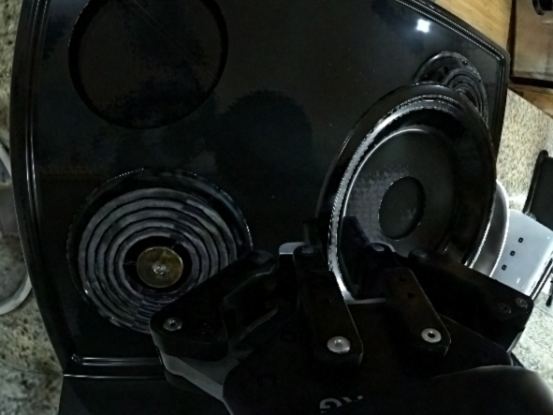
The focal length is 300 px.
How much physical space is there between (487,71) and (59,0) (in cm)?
64.3

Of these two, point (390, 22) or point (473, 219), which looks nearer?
point (473, 219)

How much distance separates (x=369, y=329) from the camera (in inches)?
3.24

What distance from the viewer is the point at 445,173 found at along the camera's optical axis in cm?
22.1

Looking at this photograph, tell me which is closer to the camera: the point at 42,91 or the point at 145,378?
the point at 42,91

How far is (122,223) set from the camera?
11.38 inches

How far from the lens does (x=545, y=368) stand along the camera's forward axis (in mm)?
454

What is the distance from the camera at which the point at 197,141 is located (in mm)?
305

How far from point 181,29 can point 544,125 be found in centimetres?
98.1

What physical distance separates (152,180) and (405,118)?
251 mm

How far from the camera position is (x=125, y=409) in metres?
0.306

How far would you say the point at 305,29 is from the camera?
0.982 ft

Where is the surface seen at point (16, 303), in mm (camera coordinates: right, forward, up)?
(-381, 315, -146)

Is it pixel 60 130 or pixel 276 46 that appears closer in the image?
pixel 60 130

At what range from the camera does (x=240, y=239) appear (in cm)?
36.2

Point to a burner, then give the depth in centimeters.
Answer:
(159, 272), 32.3 centimeters

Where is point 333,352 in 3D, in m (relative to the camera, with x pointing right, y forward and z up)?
(0.013, 0.066, -0.035)

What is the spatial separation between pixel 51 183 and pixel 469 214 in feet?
1.346
